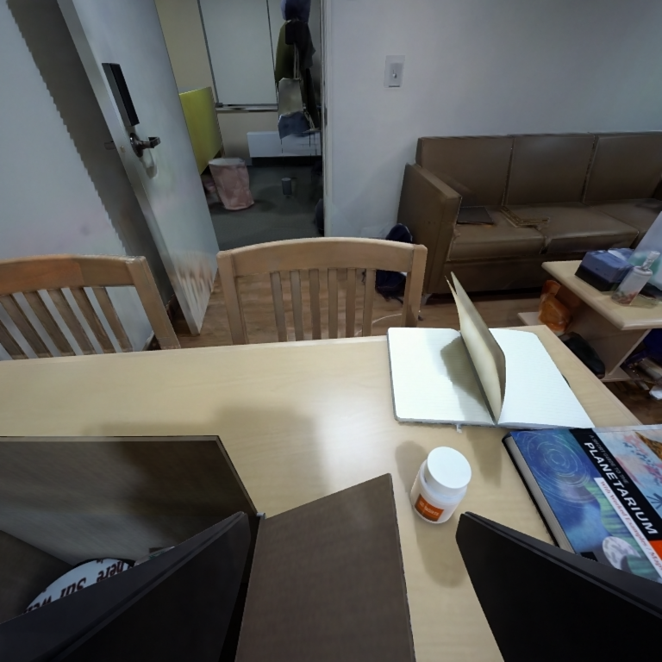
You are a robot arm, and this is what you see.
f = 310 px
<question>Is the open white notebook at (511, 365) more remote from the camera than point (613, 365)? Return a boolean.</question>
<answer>False</answer>
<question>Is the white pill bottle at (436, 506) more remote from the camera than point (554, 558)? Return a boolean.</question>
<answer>True</answer>
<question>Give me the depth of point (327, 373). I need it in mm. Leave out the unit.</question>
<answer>535</answer>
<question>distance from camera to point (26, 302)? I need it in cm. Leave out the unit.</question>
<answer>93.8</answer>
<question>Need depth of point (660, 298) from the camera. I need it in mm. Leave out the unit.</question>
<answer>1243</answer>
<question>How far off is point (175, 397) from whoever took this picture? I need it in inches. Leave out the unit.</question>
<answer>19.6</answer>
